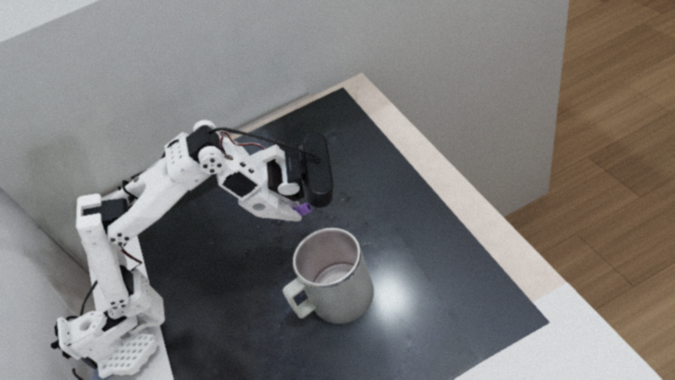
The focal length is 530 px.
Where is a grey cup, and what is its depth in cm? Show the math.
Position in the image: (329, 293)
Opposite edges: (309, 234), (340, 323)
Size in the image = √((340 - 309)² + (323 - 234)²) = 94 px
Real size ≈ 12.5 cm
Distance = focal length × real size / size in the image = 530 × 12.5 / 94 = 70.5 cm
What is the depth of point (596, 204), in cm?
160.9
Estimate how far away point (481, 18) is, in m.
1.11
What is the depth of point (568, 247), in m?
1.53
